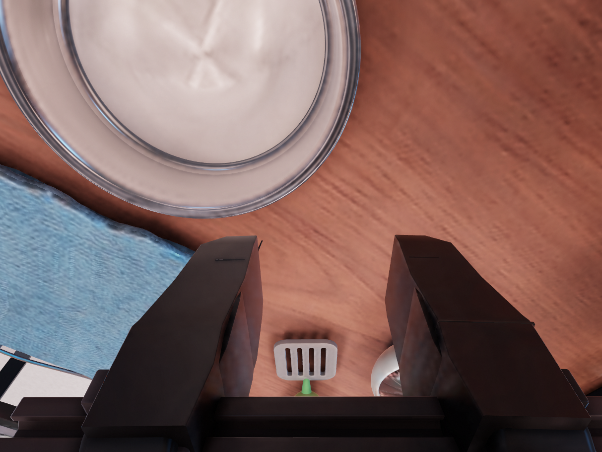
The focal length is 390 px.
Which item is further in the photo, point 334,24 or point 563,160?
point 563,160

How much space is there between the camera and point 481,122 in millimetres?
141

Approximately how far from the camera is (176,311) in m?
0.066

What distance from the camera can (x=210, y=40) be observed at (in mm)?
126

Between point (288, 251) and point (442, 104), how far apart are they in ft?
0.284

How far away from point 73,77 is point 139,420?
122 millimetres

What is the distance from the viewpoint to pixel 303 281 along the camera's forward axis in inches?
7.24

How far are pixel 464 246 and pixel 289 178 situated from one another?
0.093m

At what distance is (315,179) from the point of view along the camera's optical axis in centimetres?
15.5

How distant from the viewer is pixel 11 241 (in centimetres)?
16.0

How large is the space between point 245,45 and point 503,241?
0.435 feet

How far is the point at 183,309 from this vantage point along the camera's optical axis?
67 mm

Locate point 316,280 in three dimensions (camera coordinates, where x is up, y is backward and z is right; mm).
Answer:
(-26, -184, 8)

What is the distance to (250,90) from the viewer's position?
0.134m

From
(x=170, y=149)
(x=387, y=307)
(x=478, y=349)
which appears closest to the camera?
(x=478, y=349)

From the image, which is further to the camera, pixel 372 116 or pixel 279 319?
pixel 279 319

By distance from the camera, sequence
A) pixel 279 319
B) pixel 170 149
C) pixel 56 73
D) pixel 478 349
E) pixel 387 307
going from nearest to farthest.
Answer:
pixel 478 349, pixel 387 307, pixel 56 73, pixel 170 149, pixel 279 319

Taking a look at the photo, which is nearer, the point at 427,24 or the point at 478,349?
the point at 478,349

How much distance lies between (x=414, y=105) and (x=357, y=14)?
50 millimetres

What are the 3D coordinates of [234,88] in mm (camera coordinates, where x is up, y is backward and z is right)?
(47, -134, -23)

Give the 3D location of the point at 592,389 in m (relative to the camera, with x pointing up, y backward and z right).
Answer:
(-0.096, -0.227, 0.171)

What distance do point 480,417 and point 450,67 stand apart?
0.383 feet

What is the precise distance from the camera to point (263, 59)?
5.06 inches
